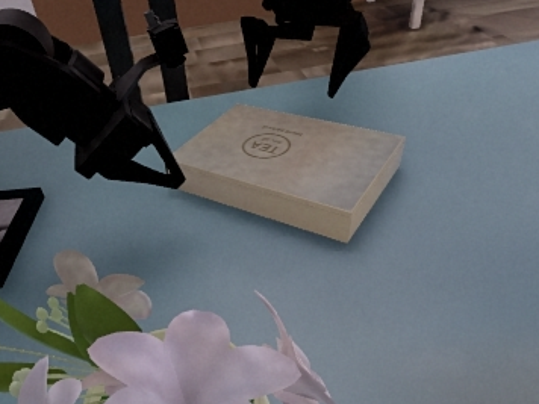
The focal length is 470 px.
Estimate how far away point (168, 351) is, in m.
0.183
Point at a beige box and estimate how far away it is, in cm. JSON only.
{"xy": [344, 180], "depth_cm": 46.8}
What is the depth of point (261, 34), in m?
0.584
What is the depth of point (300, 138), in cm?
53.9
